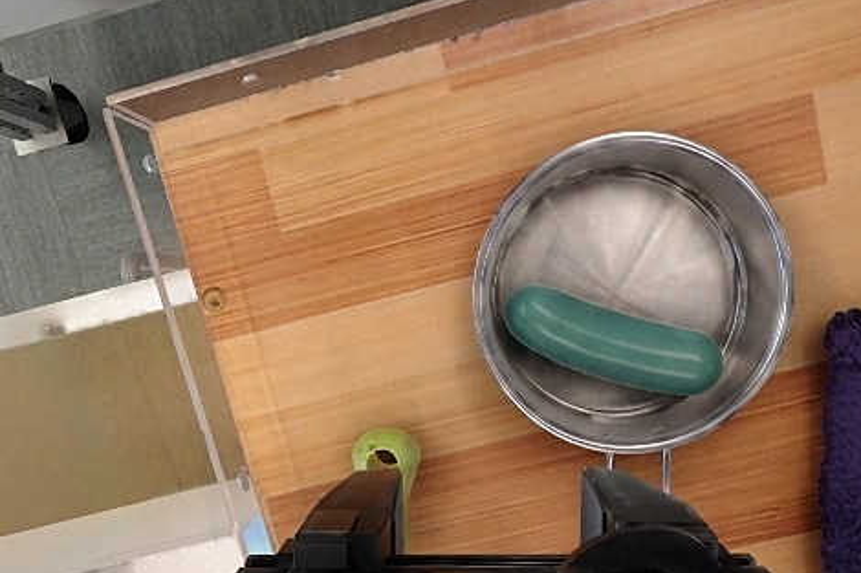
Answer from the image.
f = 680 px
Operator: If I'm the end effector, what's the offset to the white cabinet from my fingertips, in millimeters? Leave out the unit. Count right and up and forward as positive.
Robot: (-165, 51, 156)
Operator: If I'm the end effector, what's the offset to the green rounded cylinder from my fingertips, in millimeters? Leave out the unit. Count right and up and forward as positive.
Robot: (45, 34, 47)
Operator: If I'm the end effector, what's the offset to pixel (x=645, y=378) from my fingertips, in millimeters? Leave out the unit. Positive means right and up and forward.
Robot: (51, 28, 49)
Operator: If I'm the end effector, what's the offset to pixel (x=695, y=160) from my fingertips, in millimeters? Leave out the unit. Count right and up and forward as positive.
Robot: (63, 96, 47)
Operator: If I'm the end effector, what's the offset to pixel (x=739, y=350) from my fingertips, in millimeters? Leave out the unit. Count right and up and forward as positive.
Robot: (86, 36, 62)
